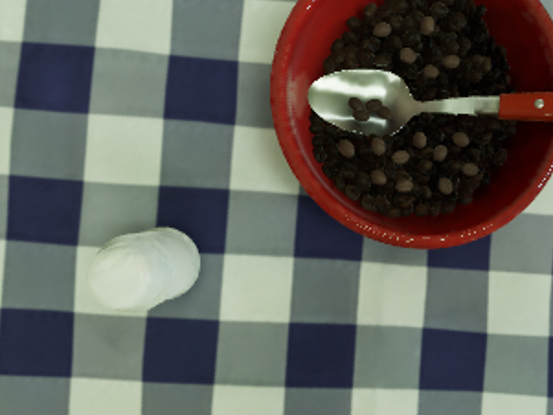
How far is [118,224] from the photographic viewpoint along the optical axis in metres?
0.290

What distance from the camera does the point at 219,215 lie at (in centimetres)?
28.6

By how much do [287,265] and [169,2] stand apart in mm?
180

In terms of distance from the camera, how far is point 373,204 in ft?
0.816

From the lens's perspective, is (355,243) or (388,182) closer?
(388,182)

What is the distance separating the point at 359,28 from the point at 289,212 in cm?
12.0

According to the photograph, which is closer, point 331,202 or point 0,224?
point 331,202

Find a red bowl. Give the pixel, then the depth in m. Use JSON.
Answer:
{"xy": [526, 160], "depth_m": 0.235}

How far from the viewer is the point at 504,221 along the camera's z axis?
220 millimetres

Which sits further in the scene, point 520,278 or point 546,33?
point 520,278

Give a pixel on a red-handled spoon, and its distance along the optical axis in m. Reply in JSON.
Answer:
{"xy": [375, 85], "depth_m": 0.265}

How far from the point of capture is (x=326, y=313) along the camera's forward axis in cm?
28.0

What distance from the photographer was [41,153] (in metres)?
0.294

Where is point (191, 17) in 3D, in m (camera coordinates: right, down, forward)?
(-0.049, -0.119, 0.290)

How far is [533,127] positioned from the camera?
238mm

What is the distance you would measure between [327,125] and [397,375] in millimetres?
165

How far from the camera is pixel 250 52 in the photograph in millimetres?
288

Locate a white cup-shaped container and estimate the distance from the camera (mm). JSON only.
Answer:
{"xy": [124, 263], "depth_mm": 216}

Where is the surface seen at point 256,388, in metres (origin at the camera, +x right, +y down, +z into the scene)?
(-0.010, 0.115, 0.282)

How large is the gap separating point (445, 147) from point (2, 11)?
0.278 meters
